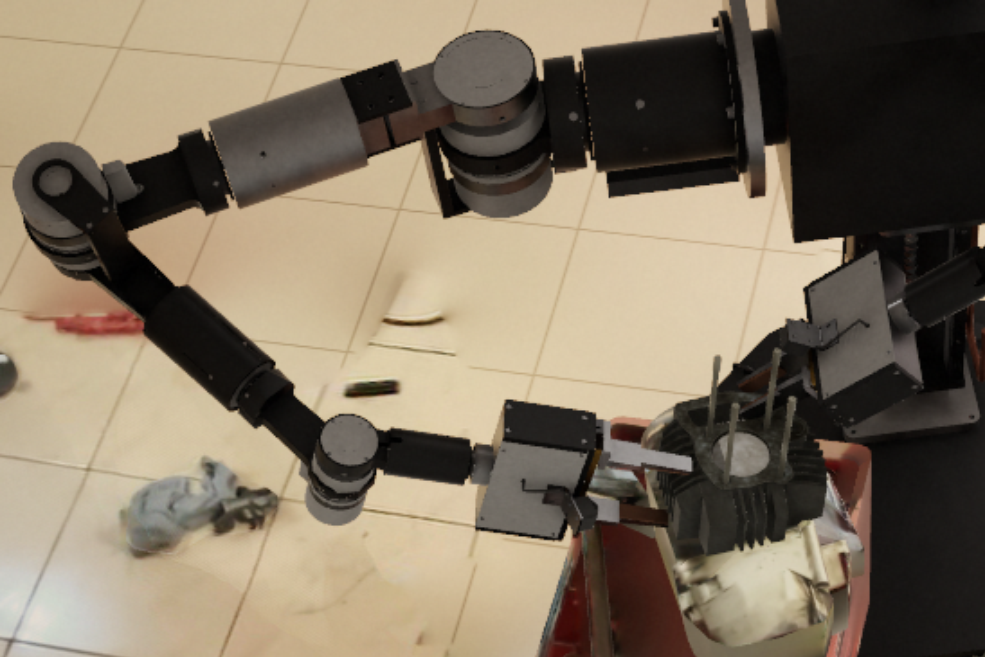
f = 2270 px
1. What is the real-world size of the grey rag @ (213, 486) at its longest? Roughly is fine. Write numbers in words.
Twenty centimetres.
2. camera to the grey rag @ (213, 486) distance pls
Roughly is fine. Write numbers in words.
Three hundred twenty-eight centimetres.
